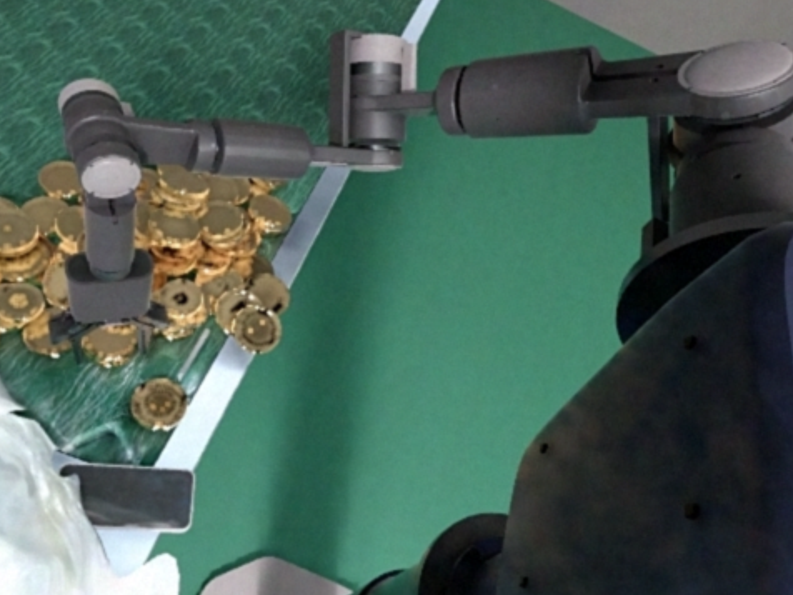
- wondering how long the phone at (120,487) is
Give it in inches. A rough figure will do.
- Around 5 inches
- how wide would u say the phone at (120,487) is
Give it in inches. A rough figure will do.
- Around 3 inches
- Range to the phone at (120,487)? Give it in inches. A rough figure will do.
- Around 30 inches
